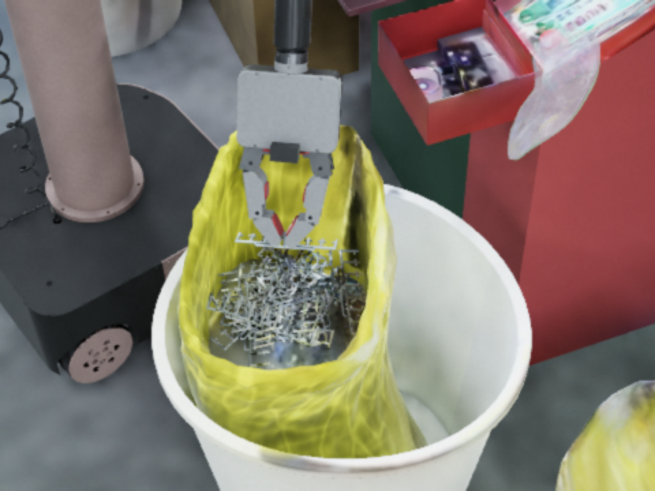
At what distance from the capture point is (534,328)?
239.1 centimetres

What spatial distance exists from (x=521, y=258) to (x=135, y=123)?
2.834 ft

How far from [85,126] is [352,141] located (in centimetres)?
52.0

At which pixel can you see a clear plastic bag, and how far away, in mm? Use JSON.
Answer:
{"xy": [568, 74], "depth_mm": 1872}

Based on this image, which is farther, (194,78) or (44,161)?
(194,78)

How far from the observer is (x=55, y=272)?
234.8 centimetres

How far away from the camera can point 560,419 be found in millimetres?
2408

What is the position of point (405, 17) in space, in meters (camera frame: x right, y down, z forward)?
(0.123, -0.357, 2.007)

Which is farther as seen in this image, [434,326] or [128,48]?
[128,48]

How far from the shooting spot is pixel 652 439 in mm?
1927

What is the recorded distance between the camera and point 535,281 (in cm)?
227.8

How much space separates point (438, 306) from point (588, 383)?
1.355 ft

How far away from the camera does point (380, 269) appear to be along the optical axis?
190.5cm

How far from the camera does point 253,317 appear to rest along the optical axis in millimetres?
2013

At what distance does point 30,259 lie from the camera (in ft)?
7.77

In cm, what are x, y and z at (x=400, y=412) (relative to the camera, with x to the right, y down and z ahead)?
(12.5, 28.7, 220.2)

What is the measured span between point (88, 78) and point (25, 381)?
0.65 metres

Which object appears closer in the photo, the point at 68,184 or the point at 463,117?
the point at 463,117

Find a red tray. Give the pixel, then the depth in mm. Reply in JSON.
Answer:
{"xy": [474, 108], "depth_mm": 1915}
